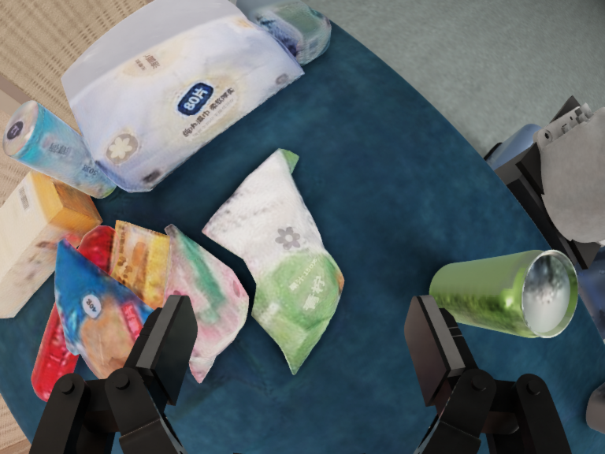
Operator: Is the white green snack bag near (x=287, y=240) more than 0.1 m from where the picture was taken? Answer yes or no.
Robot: Yes
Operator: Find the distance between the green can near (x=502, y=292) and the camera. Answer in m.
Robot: 0.156 m
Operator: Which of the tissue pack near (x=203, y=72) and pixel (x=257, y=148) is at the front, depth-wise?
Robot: The tissue pack near (x=203, y=72)
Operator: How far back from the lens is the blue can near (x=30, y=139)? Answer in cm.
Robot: 17.0 cm
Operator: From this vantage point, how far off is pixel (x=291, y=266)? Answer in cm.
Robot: 23.8 cm
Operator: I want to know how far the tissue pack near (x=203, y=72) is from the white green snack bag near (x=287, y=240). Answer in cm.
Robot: 16.7 cm
